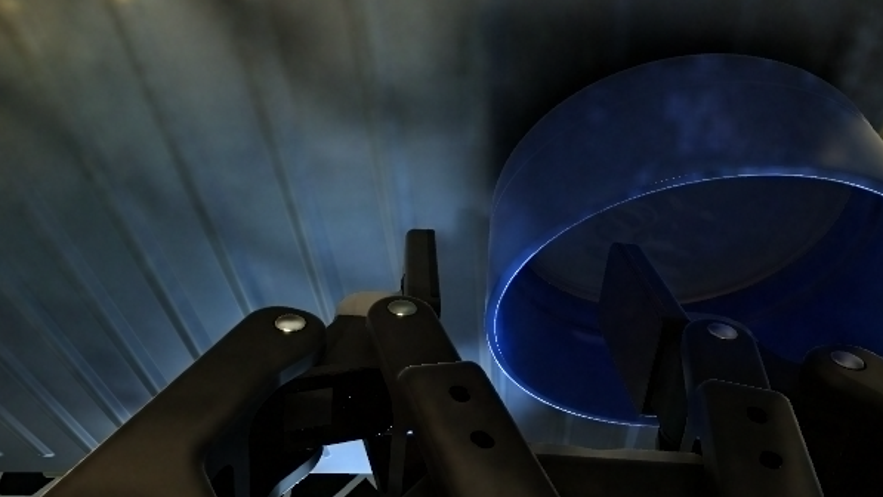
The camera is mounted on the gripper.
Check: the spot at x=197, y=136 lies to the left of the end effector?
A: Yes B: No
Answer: A
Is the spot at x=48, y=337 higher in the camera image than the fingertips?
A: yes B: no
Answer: B
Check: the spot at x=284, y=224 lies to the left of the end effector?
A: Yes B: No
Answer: A
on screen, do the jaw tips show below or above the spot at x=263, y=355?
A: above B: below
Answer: A
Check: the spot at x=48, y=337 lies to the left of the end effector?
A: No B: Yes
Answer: B
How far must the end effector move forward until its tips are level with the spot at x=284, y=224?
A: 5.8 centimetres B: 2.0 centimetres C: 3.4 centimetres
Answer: A
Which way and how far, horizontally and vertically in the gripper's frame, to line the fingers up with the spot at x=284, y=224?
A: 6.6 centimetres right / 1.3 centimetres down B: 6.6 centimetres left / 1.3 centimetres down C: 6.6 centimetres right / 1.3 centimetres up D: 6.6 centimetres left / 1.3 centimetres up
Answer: B
